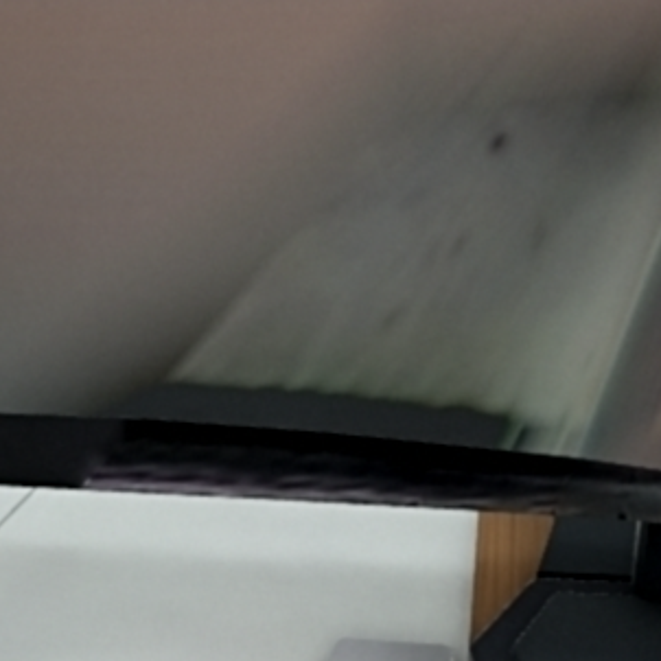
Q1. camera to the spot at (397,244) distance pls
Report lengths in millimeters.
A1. About 295 mm.

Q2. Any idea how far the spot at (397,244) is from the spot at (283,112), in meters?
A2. About 0.060 m.

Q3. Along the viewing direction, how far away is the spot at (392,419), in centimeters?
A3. About 30.9 cm.

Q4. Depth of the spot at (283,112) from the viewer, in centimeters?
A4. About 29.2 cm.

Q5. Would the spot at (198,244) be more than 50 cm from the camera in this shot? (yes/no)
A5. No.

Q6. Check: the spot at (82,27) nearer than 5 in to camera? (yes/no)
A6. No.

